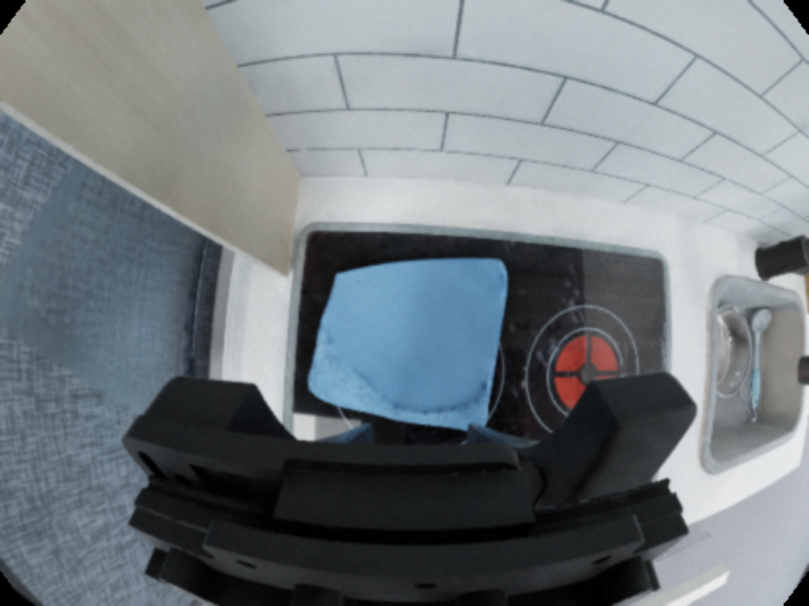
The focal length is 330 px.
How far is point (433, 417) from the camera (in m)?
0.19
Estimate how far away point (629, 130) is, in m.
0.13
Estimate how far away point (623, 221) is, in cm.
21.3
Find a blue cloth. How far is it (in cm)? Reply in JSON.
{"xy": [433, 322], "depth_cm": 19.3}
